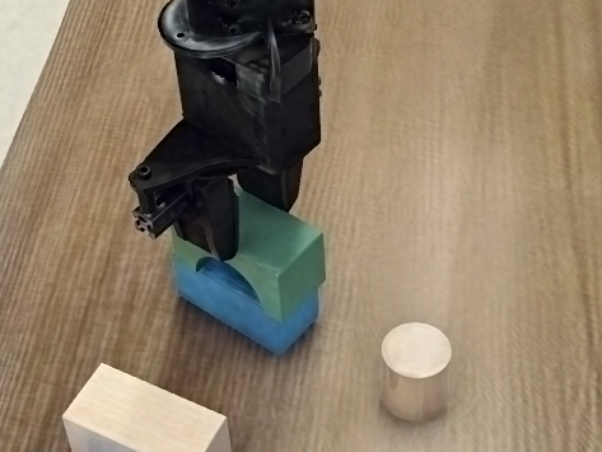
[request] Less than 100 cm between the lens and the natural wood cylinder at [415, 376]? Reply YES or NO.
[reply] YES
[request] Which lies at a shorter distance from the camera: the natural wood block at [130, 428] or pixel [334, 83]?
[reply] the natural wood block at [130, 428]
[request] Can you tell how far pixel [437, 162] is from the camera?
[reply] It's 62.5 cm away.
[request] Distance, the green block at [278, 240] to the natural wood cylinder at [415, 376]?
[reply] I'd say 7.8 cm.
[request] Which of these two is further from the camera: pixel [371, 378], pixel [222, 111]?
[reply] I'd go with pixel [371, 378].
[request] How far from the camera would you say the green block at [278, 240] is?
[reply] I'd say 50.7 cm.
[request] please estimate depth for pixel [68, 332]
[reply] Roughly 55.7 cm from the viewpoint.
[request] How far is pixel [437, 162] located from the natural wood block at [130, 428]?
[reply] Just about 22.4 cm.
